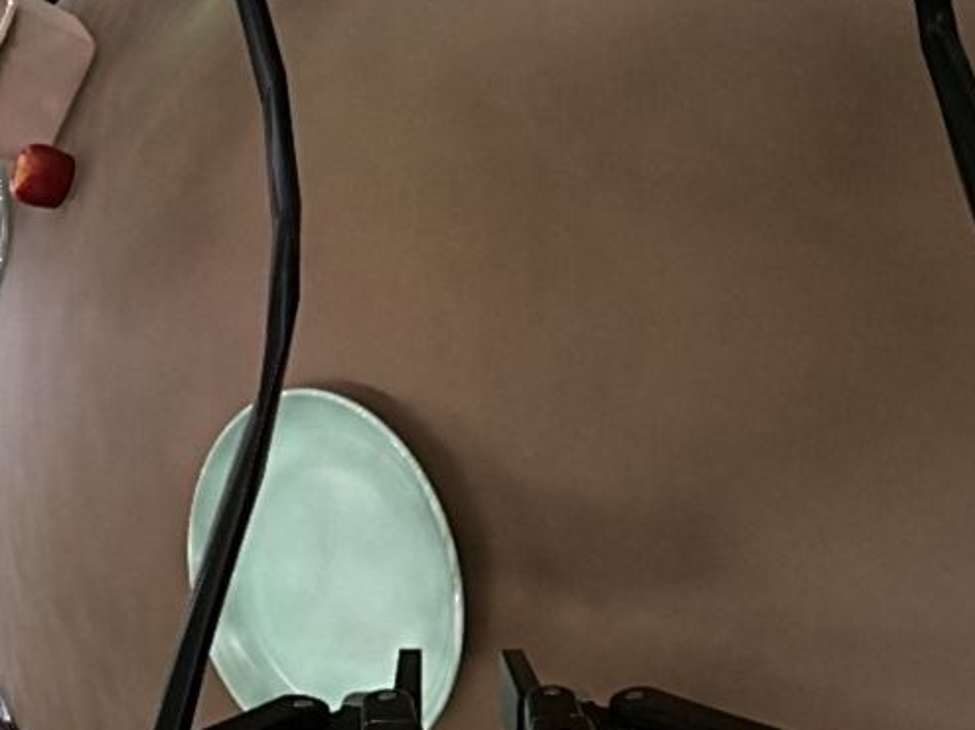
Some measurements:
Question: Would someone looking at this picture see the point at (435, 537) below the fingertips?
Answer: No.

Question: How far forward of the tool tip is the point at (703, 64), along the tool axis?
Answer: That'd be 24 millimetres.

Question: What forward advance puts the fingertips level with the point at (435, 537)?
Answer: 95 millimetres in the pointing direction.

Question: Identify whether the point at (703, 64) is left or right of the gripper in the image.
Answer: Hmm, right.

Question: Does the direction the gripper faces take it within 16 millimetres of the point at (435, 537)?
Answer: No

